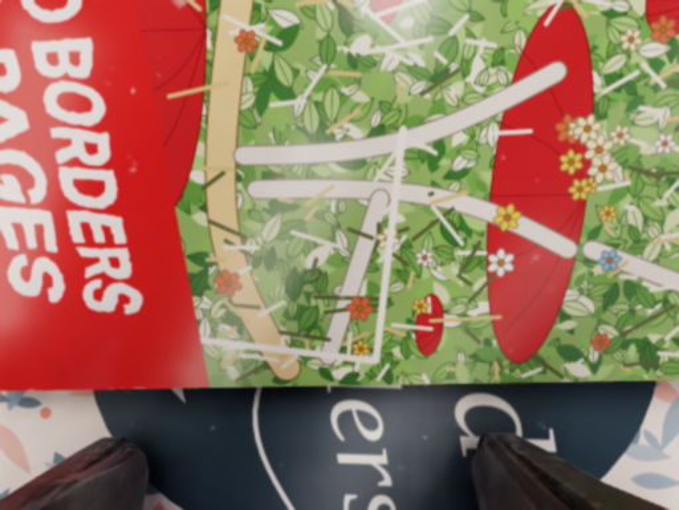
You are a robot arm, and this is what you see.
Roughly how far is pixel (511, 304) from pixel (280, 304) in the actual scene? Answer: 4.2 cm
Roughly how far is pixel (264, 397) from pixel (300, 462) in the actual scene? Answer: 1.6 cm
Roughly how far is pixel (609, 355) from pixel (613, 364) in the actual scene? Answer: 0.2 cm
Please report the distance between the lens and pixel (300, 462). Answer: 14.7 cm
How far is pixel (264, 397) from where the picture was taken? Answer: 14.8 cm
